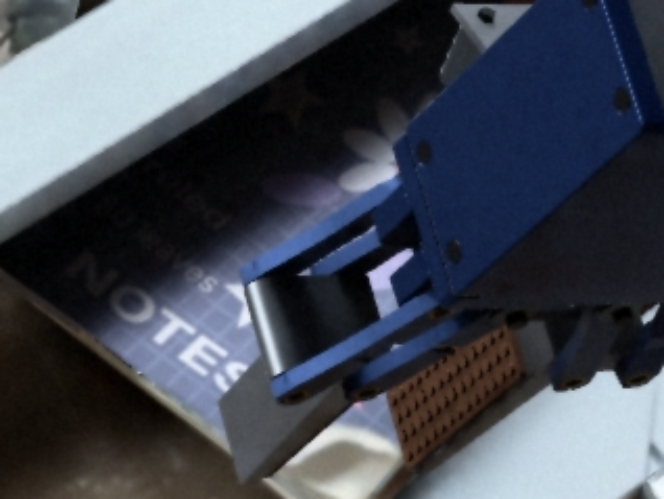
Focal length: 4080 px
1. I'm trying to tell which is farther from the camera, pixel (600, 266) or pixel (224, 195).
Pixel (224, 195)
2. Not the pixel distance, the real one: how far is pixel (600, 266) from pixel (224, 195)? A rough figure will do.
About 0.5 metres
3. How far from the camera would you say pixel (136, 136) is? A rough figure will do.
About 1.3 metres
4. Camera-to-pixel (241, 241) range? A rough figure will do.
About 1.3 metres
5. So how far away from us is pixel (385, 124) in this picture? A rough figure will do.
About 1.4 metres
6. How far is pixel (594, 487) to pixel (136, 136)? A rough figure will do.
About 0.2 metres
